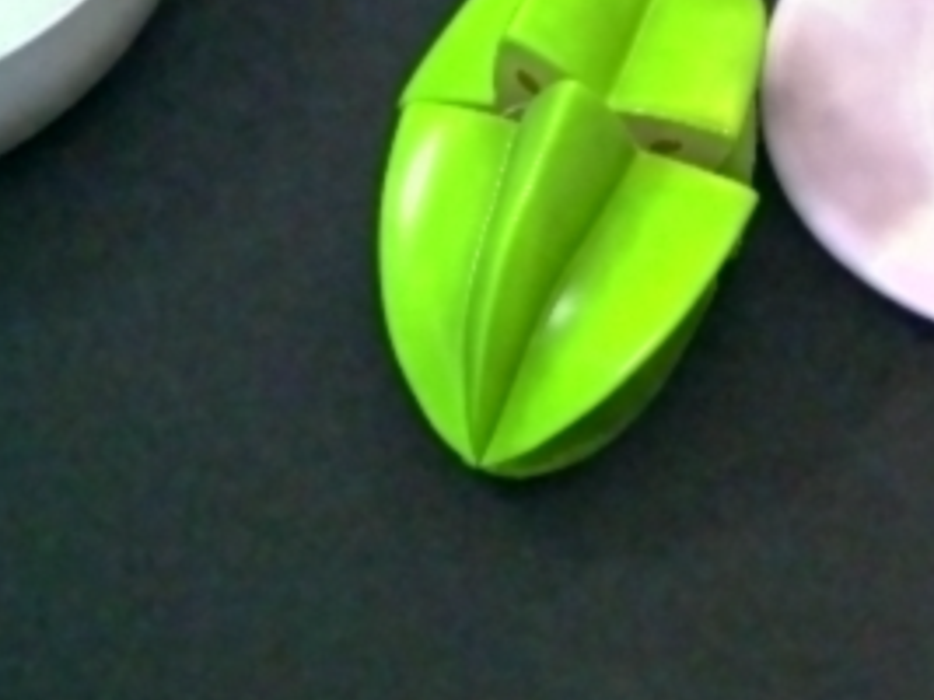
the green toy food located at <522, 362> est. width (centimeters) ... 4.6
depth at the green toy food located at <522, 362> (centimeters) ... 69.6
